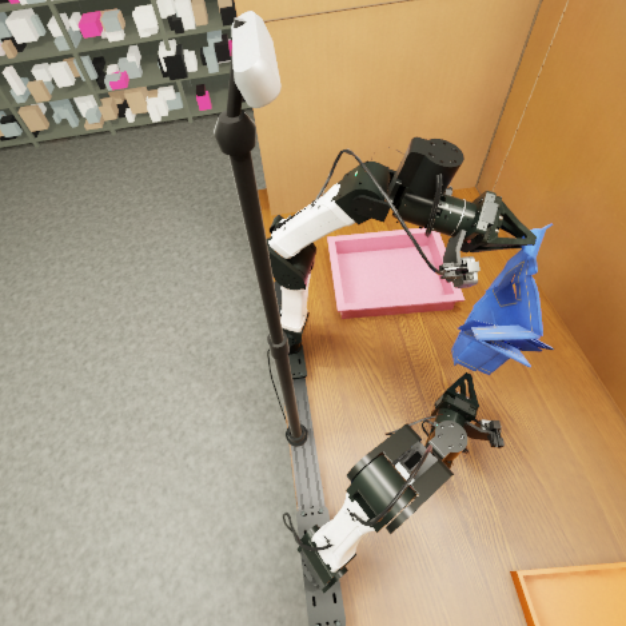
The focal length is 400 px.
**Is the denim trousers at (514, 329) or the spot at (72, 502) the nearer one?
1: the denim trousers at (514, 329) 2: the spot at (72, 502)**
1

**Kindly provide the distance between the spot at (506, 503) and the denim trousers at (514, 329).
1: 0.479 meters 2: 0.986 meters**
1

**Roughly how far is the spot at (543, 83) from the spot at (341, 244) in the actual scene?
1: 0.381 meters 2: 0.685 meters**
2

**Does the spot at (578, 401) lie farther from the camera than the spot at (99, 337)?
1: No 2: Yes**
1

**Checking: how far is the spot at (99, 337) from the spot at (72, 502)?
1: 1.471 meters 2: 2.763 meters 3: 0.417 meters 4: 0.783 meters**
4

